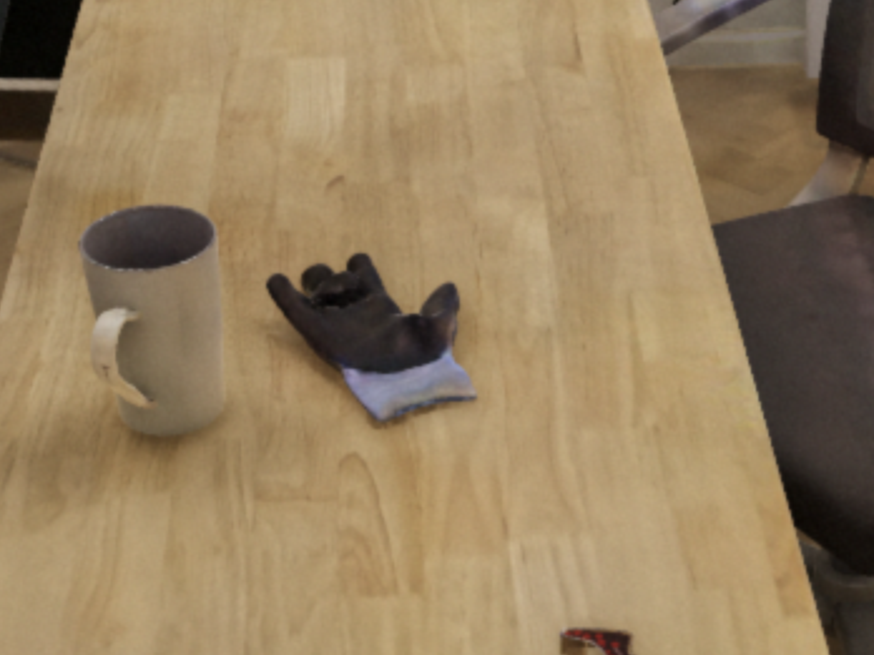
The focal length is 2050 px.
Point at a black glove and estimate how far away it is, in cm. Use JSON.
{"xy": [345, 322], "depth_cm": 138.8}
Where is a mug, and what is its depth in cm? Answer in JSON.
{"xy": [151, 350], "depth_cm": 126.5}
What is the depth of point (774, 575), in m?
1.20
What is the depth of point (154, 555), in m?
1.21
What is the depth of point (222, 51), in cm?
177.6
